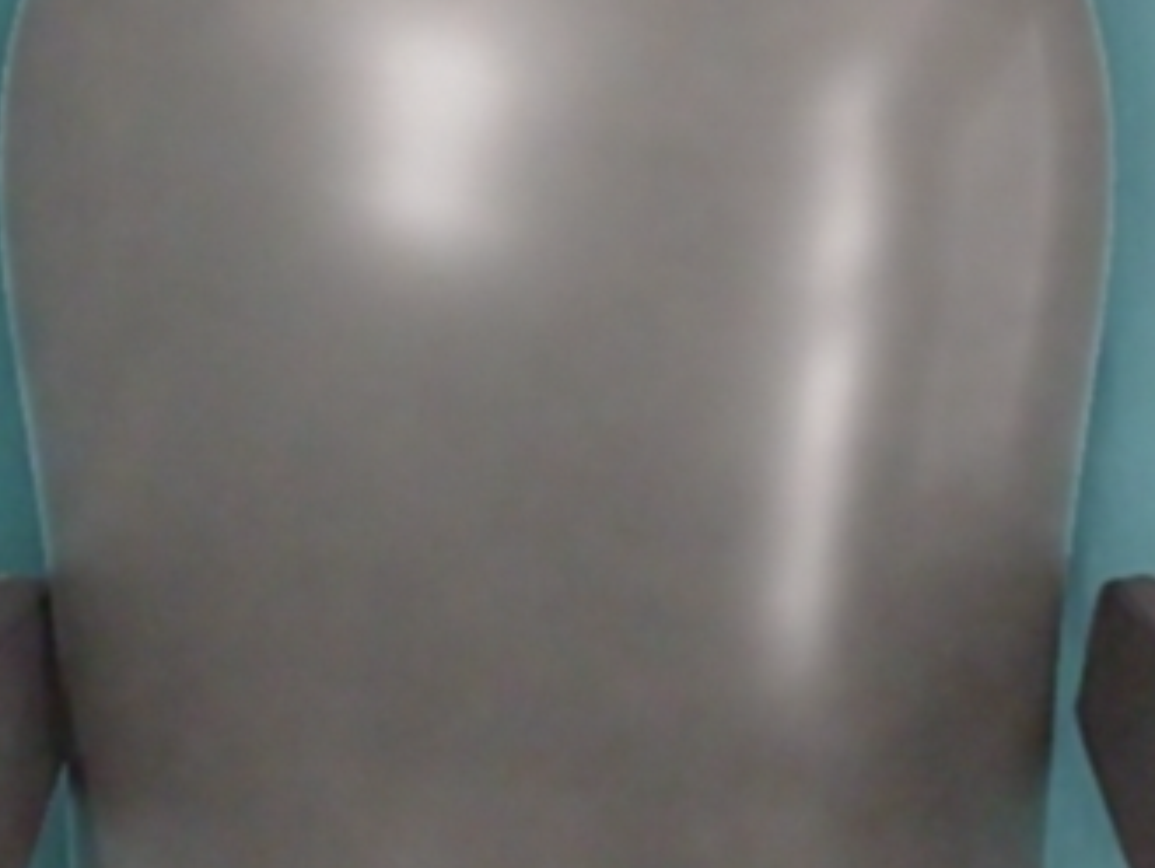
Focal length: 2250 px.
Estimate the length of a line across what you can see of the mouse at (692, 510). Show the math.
Real span ≈ 5.7 cm
Edges: (38, 510), (1073, 510)
Span in pixels = 1073 - 38 = 1035 px
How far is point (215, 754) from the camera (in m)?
0.122
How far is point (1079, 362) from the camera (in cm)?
12.4
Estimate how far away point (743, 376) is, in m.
0.113
